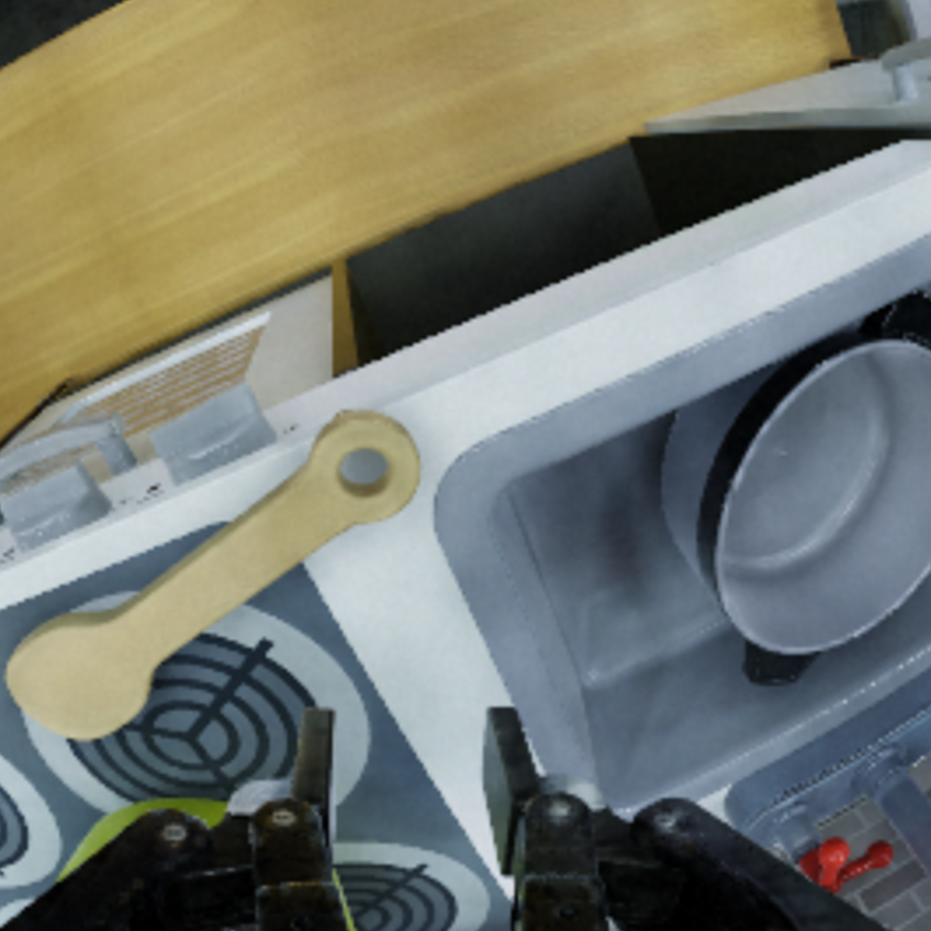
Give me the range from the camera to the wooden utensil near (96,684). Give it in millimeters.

Around 196mm

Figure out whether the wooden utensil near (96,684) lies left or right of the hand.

Left

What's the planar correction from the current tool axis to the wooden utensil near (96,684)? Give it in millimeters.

Left 91mm; down 11mm

